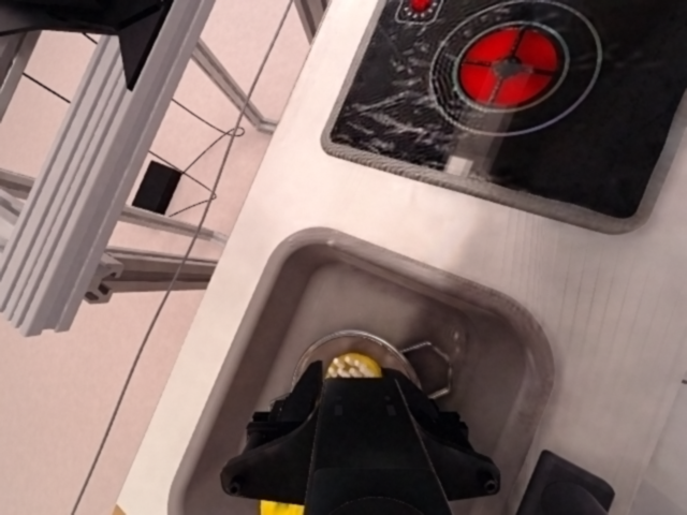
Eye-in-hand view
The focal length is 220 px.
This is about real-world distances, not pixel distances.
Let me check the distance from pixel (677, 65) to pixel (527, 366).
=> About 17.6 cm.
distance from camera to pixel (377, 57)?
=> About 15.5 cm.
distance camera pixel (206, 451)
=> About 15.7 cm.
